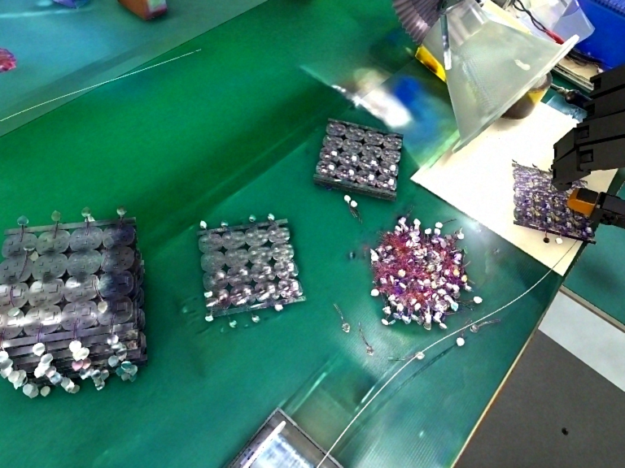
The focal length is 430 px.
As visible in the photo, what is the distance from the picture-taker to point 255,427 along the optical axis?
392 mm

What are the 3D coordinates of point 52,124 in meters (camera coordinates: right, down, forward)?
(-0.340, -0.143, 0.557)

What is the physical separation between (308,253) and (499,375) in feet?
0.785

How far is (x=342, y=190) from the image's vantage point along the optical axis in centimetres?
54.7

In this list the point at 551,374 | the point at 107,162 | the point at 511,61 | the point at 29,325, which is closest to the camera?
the point at 29,325

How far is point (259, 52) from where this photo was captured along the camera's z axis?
67.7cm

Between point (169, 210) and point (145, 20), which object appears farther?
point (145, 20)

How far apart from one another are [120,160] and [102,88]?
13.8 cm

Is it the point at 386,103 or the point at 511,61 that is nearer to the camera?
the point at 511,61

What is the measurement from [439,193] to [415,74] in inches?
9.47

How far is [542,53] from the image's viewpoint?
1.512 feet

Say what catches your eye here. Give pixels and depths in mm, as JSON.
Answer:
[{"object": "translucent fume extractor", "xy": [465, 40], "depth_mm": 488}, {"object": "square grey panel", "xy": [214, 294], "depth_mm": 452}]

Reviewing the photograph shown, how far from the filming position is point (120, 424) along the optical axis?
0.383 meters

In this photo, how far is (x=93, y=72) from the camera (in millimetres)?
613

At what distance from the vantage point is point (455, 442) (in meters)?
0.403

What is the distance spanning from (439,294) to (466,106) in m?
0.221

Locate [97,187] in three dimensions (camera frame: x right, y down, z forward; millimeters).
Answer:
(-260, -56, 514)

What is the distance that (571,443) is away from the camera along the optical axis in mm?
773
